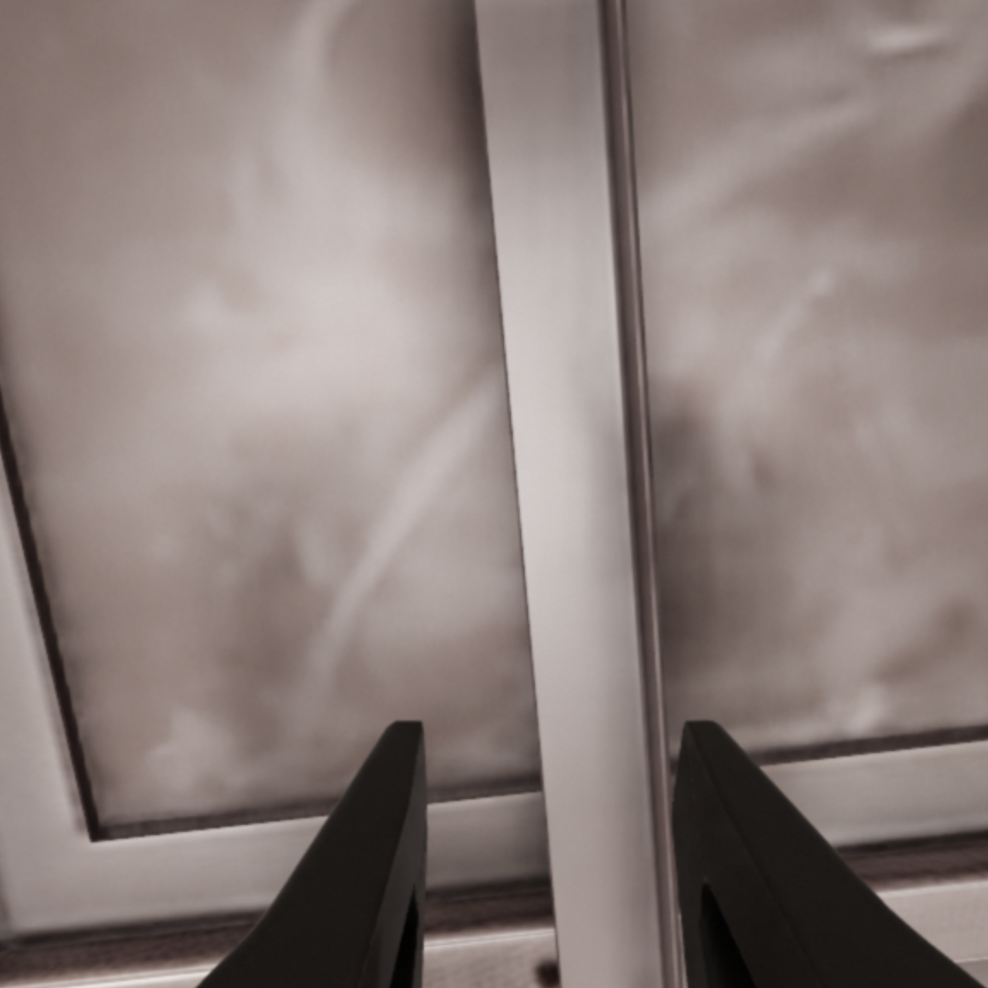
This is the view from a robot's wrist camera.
[request] What's the approach distance from the fingertips to the long silver metal strip seen at (594, 366)? Reply in plain English.
[reply] Still 3.0 inches.
[request] Operator check: pixel (625, 897) left or right of TCP? Reply in plain English.
[reply] Right for pixel (625, 897).
[request] What's the lateral misalignment of the long silver metal strip seen at (594, 366) relative to the jaws? Reply in plain English.
[reply] Should be 0.4 inches right.
[request] what's the side-to-side gap from the fingers to pixel (839, 630)
Reply in plain English.
[reply] Roughly 2.3 inches right for pixel (839, 630).
[request] Give the lateral move that would center the gripper on pixel (174, 553). Reply in plain English.
[reply] It comes to 2.5 inches left.
